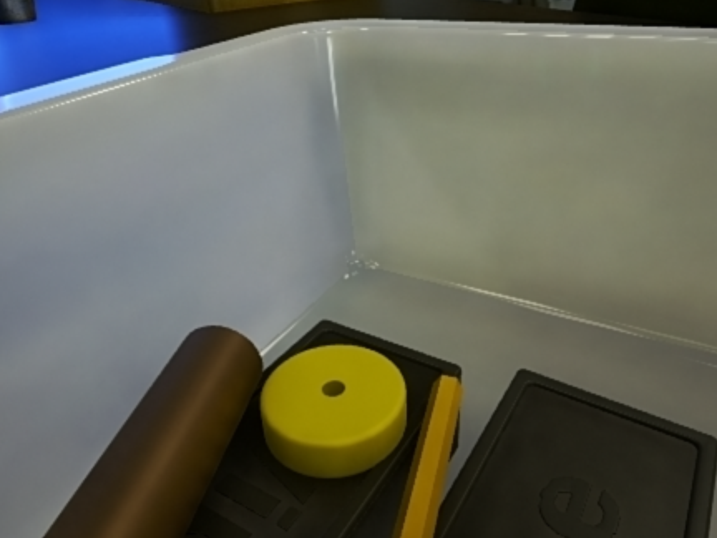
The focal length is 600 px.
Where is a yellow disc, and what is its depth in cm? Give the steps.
Pixel: (344, 402)
Edges: (260, 411), (406, 411)
Size in the image = 406 - 260 = 146 px
Actual size ≈ 3.3 cm
Distance from the camera = focal length · actual size / size in the image = 600 · 3.3 / 146 = 13.6 cm
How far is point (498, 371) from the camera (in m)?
0.20
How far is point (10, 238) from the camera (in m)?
0.14
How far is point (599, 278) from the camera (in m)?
0.21
